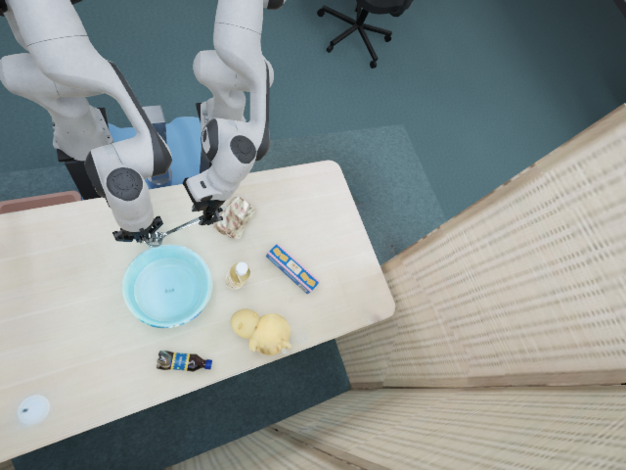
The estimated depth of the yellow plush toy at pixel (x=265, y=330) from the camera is 1.2 m.
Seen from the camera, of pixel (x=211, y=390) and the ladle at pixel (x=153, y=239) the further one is pixel (x=211, y=390).
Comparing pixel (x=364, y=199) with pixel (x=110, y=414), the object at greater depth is pixel (x=364, y=199).
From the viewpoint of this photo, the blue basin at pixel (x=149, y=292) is 1.2 m away.
